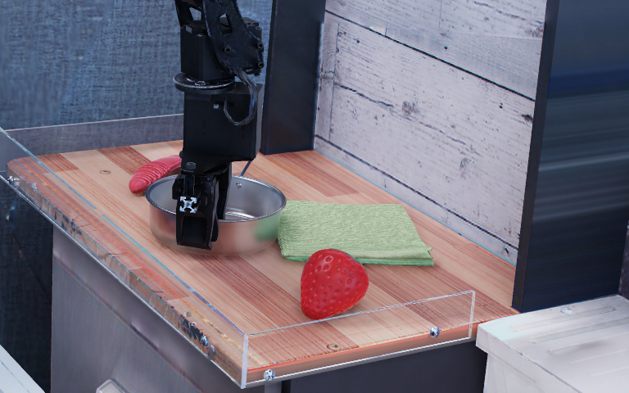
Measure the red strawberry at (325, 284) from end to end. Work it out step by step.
Physical size: about 4.2 cm
Edge pixels: (300, 284), (368, 284)
Size in the image = 368 - 300 = 68 px
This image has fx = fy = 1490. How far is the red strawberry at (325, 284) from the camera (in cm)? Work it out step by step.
Distance from the camera = focal length * physical size / size in the image = 1490 * 4.2 / 68 = 92.0 cm
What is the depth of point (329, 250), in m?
0.921
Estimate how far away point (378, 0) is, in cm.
112.4
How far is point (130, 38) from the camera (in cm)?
125.1
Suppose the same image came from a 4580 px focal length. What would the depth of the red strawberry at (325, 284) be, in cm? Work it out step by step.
Distance from the camera = focal length * physical size / size in the image = 4580 * 4.2 / 68 = 282.9 cm
